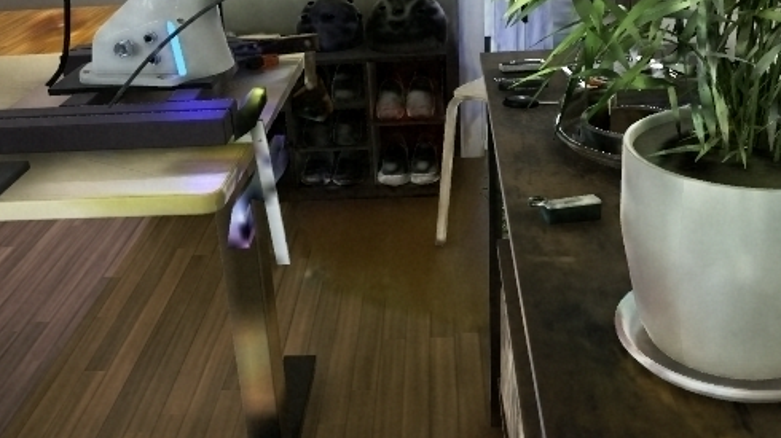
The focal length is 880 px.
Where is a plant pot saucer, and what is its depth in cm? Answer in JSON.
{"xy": [631, 332], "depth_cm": 68.3}
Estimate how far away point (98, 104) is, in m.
1.24
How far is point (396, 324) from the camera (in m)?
2.14
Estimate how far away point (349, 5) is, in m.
2.74
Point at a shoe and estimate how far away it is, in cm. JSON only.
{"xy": [345, 169], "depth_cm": 282.2}
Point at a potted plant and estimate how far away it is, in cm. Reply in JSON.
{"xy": [772, 207], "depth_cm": 53.7}
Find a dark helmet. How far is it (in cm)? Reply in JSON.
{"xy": [389, 34], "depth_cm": 262.9}
